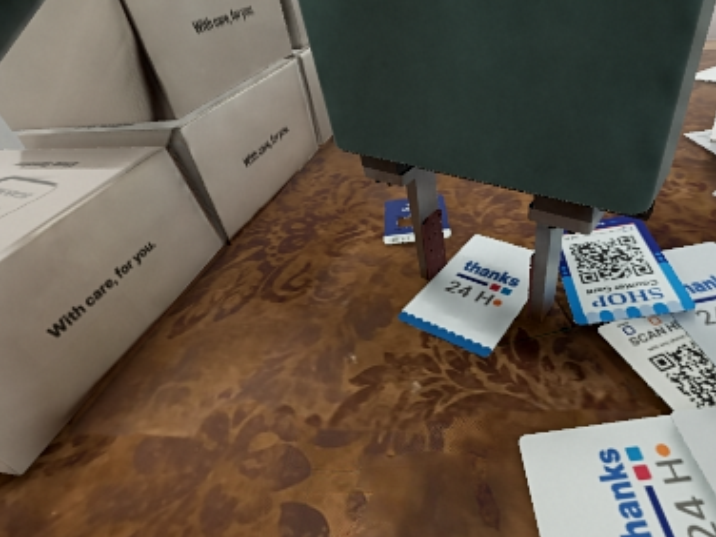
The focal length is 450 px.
measured depth of the white logo card seen at (501,275): 0.251 m
measured depth of the point at (654,37): 0.109 m
measured depth of the carton seen at (52,252): 0.230 m
measured depth of the point at (404,370): 0.217 m
measured depth of the point at (50,532): 0.197 m
measured depth of the point at (80,235): 0.242 m
